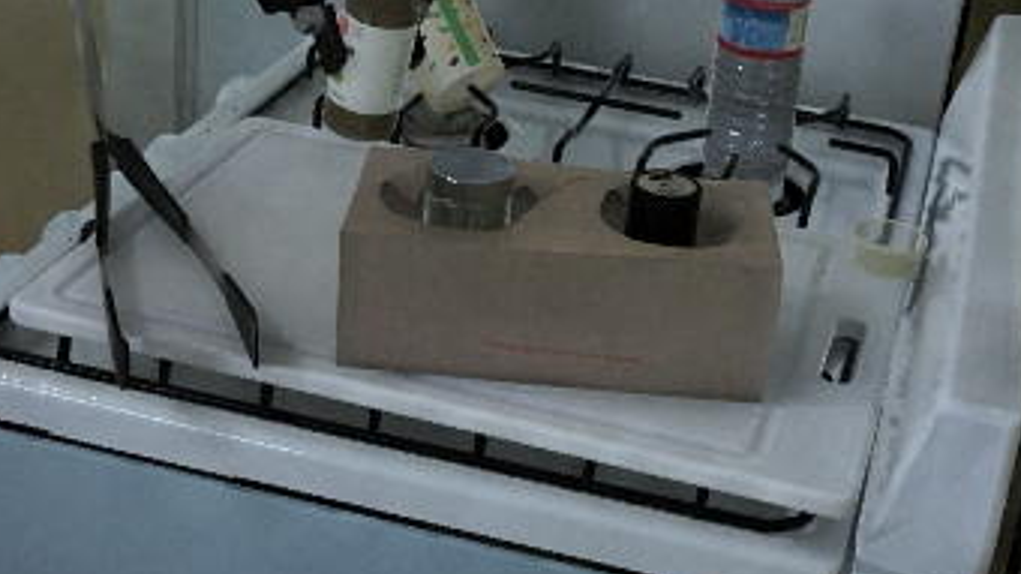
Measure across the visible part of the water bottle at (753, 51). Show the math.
Physical size ≈ 6.3 cm
Edges: (714, 47), (804, 58)
Size in the image = √((804 - 714)² + (58 - 47)²) = 91 px
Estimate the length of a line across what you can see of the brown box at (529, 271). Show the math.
Physical size ≈ 21.5 cm
Edges: (339, 253), (780, 295)
Size in the image = √((780 - 339)² + (295 - 253)²) = 443 px
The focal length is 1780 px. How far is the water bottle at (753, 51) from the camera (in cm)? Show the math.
Distance from the camera = focal length · physical size / size in the image = 1780 · 6.3 / 91 = 123.2 cm
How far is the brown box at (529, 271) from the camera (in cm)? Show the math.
Distance from the camera = focal length · physical size / size in the image = 1780 · 21.5 / 443 = 86.4 cm
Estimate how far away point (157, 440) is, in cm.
91.2
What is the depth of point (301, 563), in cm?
91.3
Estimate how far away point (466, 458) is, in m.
0.897
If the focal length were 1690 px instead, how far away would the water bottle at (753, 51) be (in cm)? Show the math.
Distance from the camera = focal length · physical size / size in the image = 1690 · 6.3 / 91 = 117.0 cm
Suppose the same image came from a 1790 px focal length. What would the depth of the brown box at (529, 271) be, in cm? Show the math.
Distance from the camera = focal length · physical size / size in the image = 1790 · 21.5 / 443 = 86.9 cm
